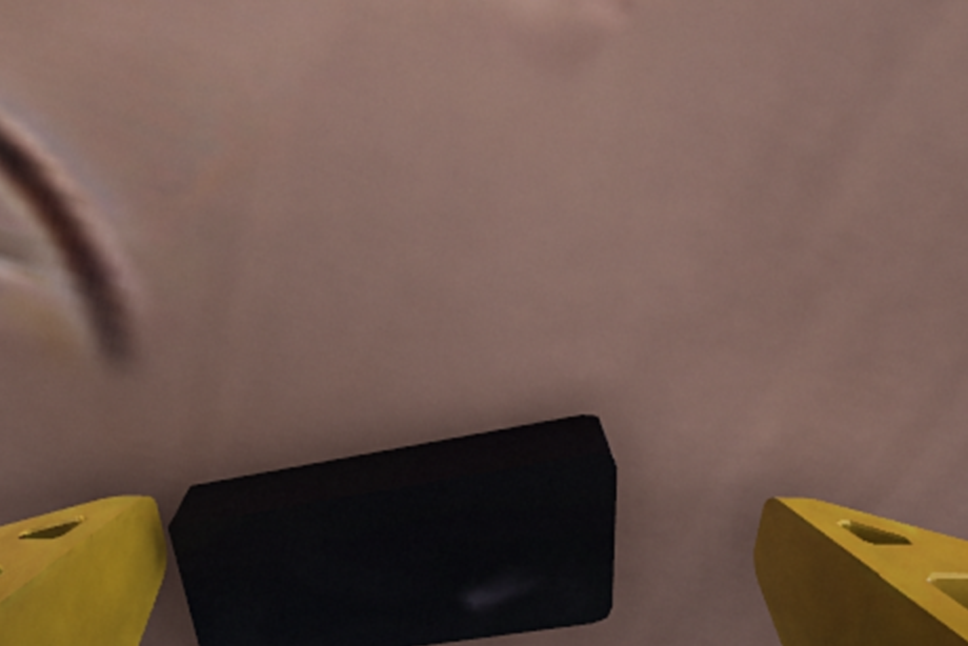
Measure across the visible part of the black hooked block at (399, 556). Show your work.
Actual size ≈ 6.3 cm
Endpoints: (185, 595), (616, 517)
Size in the image = √((616 − 185)² + (595 − 517)²) = 438 px
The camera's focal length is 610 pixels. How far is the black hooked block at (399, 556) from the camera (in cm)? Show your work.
Depth = focal length × actual size ÷ size in the image = 610 × 6.3 ÷ 438 = 8.8 cm
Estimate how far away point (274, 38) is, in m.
0.069
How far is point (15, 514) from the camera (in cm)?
9.7
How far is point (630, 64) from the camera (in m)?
0.070
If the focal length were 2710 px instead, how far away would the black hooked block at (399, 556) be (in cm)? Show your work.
Depth = focal length × actual size ÷ size in the image = 2710 × 6.3 ÷ 438 = 39.0 cm
